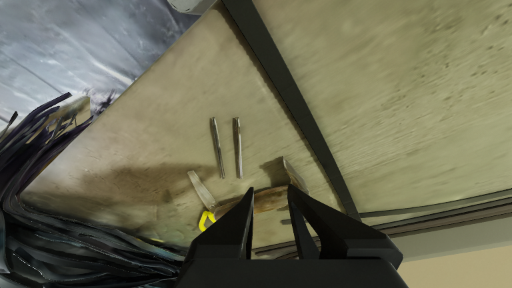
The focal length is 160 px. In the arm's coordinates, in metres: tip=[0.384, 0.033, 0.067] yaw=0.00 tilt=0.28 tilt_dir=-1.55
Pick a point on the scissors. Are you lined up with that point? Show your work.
Scissors: at (207, 201)
Spot straight below the gripper: (266, 142)
Offset right in the picture ≈ -0.089 m
Offset up in the picture ≈ -0.112 m
Picture right, in the arm's axes = (cos(yaw), sin(yaw)) = (cos(0.00), sin(0.00)) = (1.000, 0.000)
Picture up, in the arm's axes = (-sin(yaw), cos(yaw)) = (0.000, 1.000)
Move = offset right · picture right + offset up · picture up = -0.089 · (1.000, 0.000) + (-0.112) · (0.000, 1.000) = (-0.089, -0.112) m
Goal = tip + move = (0.384, 0.033) + (-0.089, -0.112) = (0.295, -0.079) m
Distance to move = √((-0.089)² + (-0.112)²) = 0.143 m
Lined up (within 0.02 m)? 0.143 ≥ 0.02, so no
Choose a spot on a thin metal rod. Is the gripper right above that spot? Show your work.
Thin metal rod: at (240, 168)
Spot straight below the gripper: (266, 142)
Offset right in the picture ≈ -0.032 m
Offset up in the picture ≈ -0.038 m
Picture right, in the arm's axes = (cos(yaw), sin(yaw)) = (cos(0.00), sin(0.00)) = (1.000, 0.000)
Picture up, in the arm's axes = (-sin(yaw), cos(yaw)) = (0.000, 1.000)
Move = offset right · picture right + offset up · picture up = -0.032 · (1.000, 0.000) + (-0.038) · (0.000, 1.000) = (-0.032, -0.038) m
Goal = tip + move = (0.384, 0.033) + (-0.032, -0.038) = (0.352, -0.005) m
Distance to move = √((-0.032)² + (-0.038)²) = 0.050 m
Lined up (within 0.02 m)? 0.050 ≥ 0.02, so no
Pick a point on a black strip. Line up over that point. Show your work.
Black strip: at (285, 80)
Spot straight below the gripper: (266, 142)
Offset right in the picture ≈ 0.013 m
Offset up in the picture ≈ 0.072 m
Picture right, in the arm's axes = (cos(yaw), sin(yaw)) = (cos(0.00), sin(0.00)) = (1.000, 0.000)
Picture up, in the arm's axes = (-sin(yaw), cos(yaw)) = (0.000, 1.000)
Move = offset right · picture right + offset up · picture up = 0.013 · (1.000, 0.000) + 0.072 · (0.000, 1.000) = (0.013, 0.072) m
Goal = tip + move = (0.384, 0.033) + (0.013, 0.072) = (0.397, 0.105) m
Distance to move = √(0.013² + 0.072²) = 0.073 m
Already lined up (within 0.02 m)? 0.073 ≥ 0.02, so no
